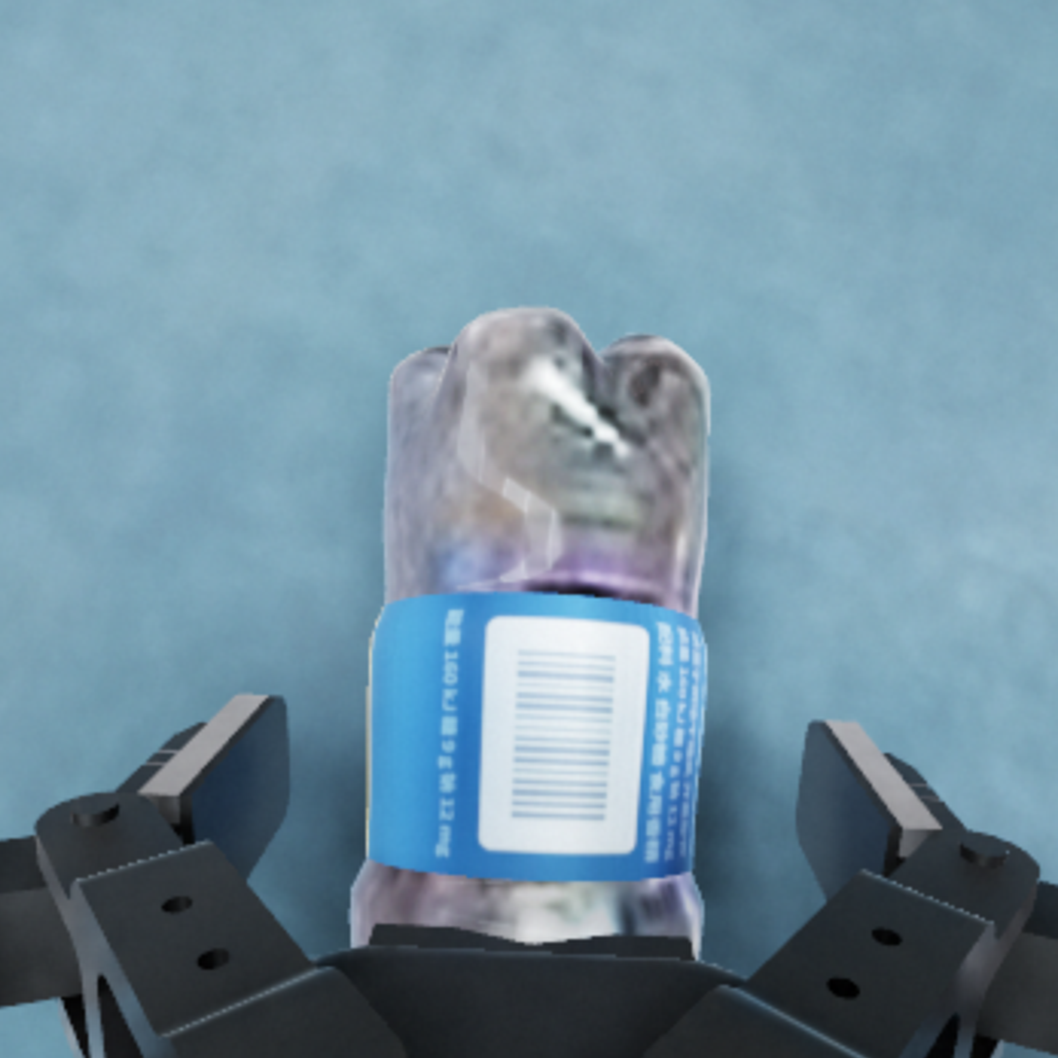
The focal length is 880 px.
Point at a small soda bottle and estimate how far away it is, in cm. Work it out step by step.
Position in the image: (525, 452)
Opposite edges: (375, 625), (701, 636)
Size in pixels = √((701 - 375)² + (636 - 625)²) = 326 px
Real size ≈ 5.1 cm
Distance = focal length × real size / size in pixels = 880 × 5.1 / 326 = 13.8 cm
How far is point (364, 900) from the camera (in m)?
0.131
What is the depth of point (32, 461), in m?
0.190
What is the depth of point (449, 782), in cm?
12.5
